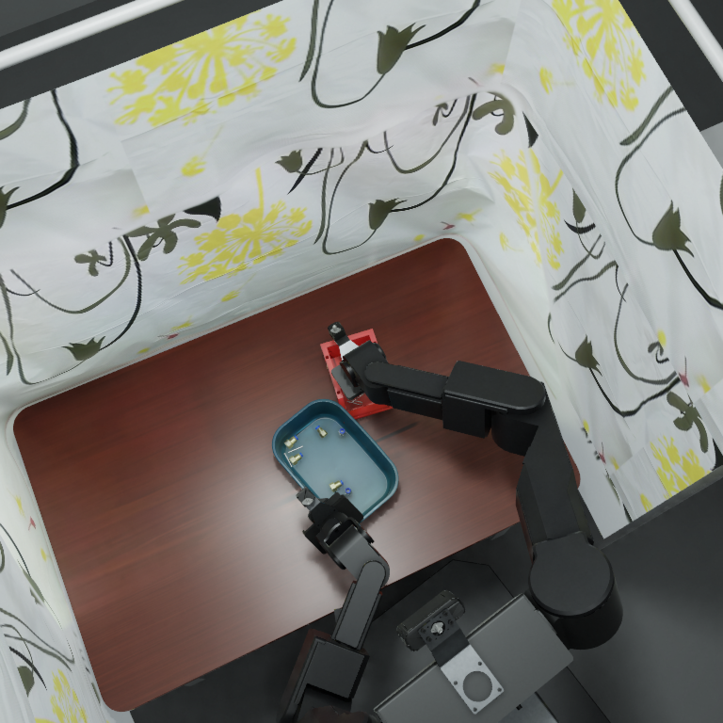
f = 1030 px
The camera is separated from the surface at <459, 619> by 2.4 metres.
The segment joining the surface at <206, 707> and the blue container at pixel <357, 447> has a length of 1.0 metres.
The segment joining the surface at <497, 536> and the surface at <195, 15> has a length of 1.9 metres.
Depth-wise, the surface at <206, 707> exceeds the surface at <288, 442> by 0.6 metres.
For the surface at <606, 690> versus the blue container at pixel <357, 447>, closer to the camera is the blue container at pixel <357, 447>.
